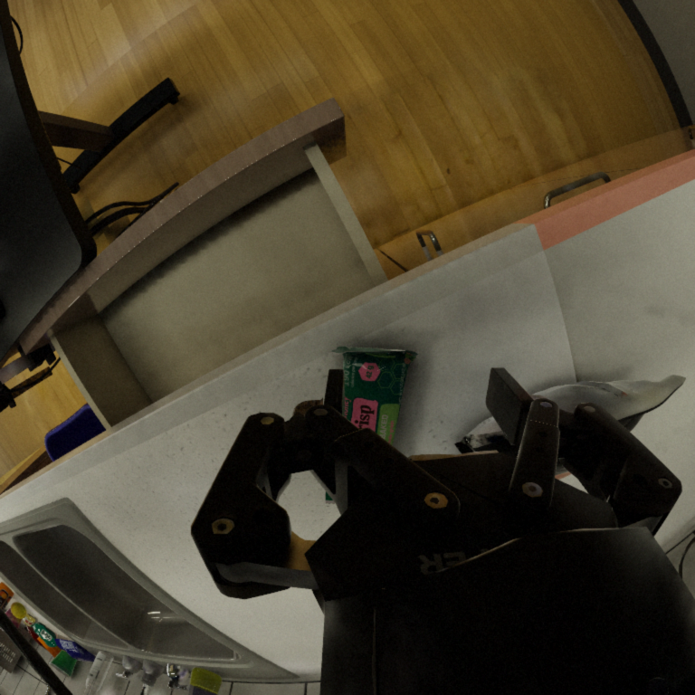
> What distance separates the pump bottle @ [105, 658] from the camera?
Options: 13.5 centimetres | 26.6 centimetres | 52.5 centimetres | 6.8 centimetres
52.5 centimetres
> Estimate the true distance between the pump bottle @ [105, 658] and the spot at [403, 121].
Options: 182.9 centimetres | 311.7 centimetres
182.9 centimetres
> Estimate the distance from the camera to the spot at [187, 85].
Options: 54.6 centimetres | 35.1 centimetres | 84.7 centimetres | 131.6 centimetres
84.7 centimetres
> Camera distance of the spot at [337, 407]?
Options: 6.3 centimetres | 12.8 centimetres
12.8 centimetres
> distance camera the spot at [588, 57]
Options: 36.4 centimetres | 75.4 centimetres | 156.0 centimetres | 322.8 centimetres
75.4 centimetres
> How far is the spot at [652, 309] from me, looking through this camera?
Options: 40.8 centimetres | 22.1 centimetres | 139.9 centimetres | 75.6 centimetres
22.1 centimetres
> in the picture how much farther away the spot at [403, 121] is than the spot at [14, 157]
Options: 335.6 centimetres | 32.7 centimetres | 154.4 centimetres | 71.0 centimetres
71.0 centimetres
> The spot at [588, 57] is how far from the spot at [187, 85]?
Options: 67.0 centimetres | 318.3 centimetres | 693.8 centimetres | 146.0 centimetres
146.0 centimetres
